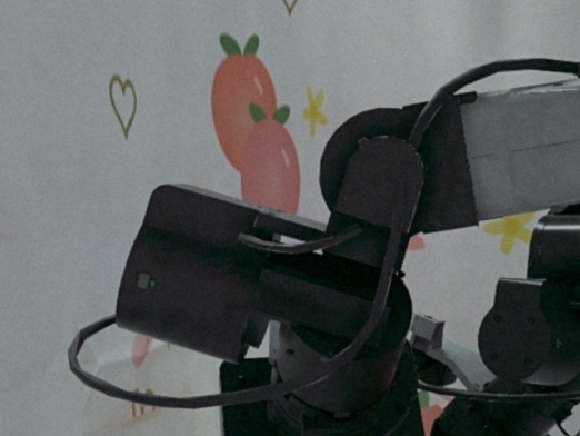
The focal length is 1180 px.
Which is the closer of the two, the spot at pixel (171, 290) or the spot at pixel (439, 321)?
The spot at pixel (171, 290) is nearer.

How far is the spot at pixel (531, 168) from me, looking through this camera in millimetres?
It's about 496 millimeters away.

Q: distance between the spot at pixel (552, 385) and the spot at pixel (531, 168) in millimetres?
I get 401 millimeters.

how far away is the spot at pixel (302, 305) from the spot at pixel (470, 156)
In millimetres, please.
It's about 96 millimeters.

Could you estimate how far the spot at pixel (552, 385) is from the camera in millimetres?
That's 859 millimeters.

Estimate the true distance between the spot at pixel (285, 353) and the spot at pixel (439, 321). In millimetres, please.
402 millimeters or so.

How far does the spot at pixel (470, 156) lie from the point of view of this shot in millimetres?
Estimated at 495 millimeters.

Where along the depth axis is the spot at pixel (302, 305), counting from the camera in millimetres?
The depth is 509 millimeters.

